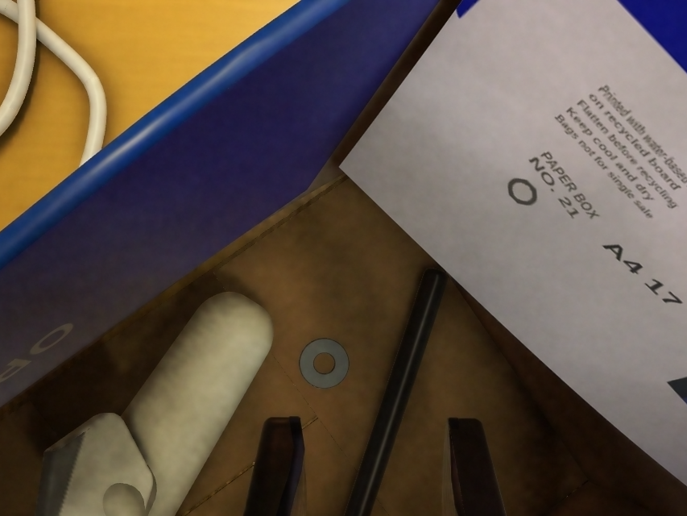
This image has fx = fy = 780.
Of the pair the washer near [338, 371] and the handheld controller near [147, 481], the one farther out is the washer.
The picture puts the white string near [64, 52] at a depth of 30 cm.
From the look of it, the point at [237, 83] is 8 cm from the camera.
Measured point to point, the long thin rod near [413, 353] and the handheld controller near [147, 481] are 11 cm apart.
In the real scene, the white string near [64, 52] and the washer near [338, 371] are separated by 16 cm, point to point.
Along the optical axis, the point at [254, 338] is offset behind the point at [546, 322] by 14 cm.
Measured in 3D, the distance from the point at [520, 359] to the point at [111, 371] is 16 cm.
